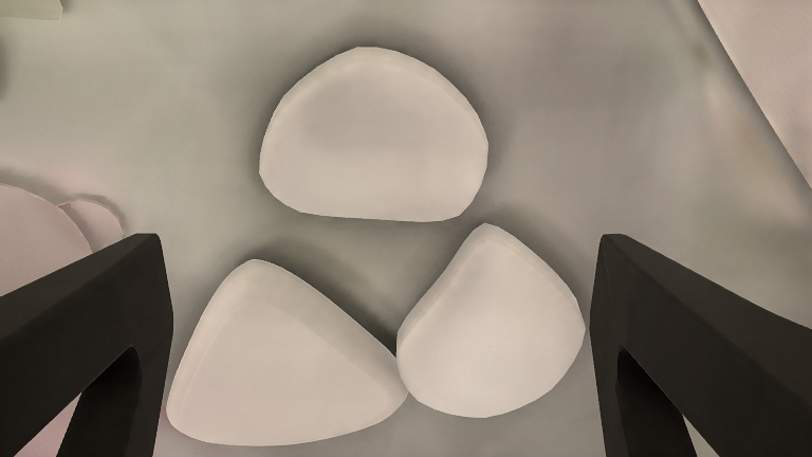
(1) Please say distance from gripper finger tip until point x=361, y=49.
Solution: 3.7 cm
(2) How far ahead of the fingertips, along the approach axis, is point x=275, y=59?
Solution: 3.6 cm
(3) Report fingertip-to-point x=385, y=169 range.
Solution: 2.7 cm
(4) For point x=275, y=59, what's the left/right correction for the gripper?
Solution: left: 1.6 cm
